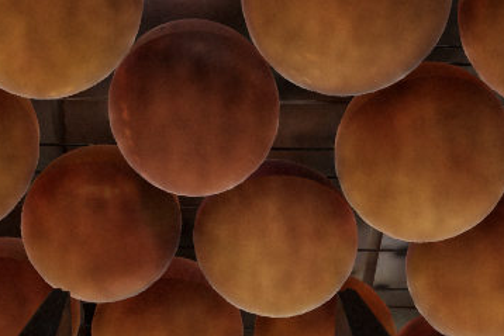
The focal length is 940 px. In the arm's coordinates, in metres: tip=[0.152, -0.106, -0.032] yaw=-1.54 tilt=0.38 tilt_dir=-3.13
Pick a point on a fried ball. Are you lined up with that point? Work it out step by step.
Fried ball: at (169, 132)
Where the gripper would land: (202, 149)
Offset right in the picture ≈ -0.006 m
Offset up in the picture ≈ 0.003 m
Picture right, in the arm's axes = (cos(yaw), sin(yaw)) = (cos(-1.54), sin(-1.54)) = (0.031, -1.000)
Picture up, in the arm's axes = (-sin(yaw), cos(yaw)) = (1.000, 0.031)
Move = offset right × picture right + offset up × picture up = -0.006 × (0.031, -1.000) + 0.003 × (1.000, 0.031) = (0.003, 0.006) m
Target = tip + move = (0.152, -0.106) + (0.003, 0.006) = (0.155, -0.100) m
Length of the move = √(0.003² + 0.006²) = 0.007 m
Lined up (within 0.02 m)? 0.007 < 0.02, so yes
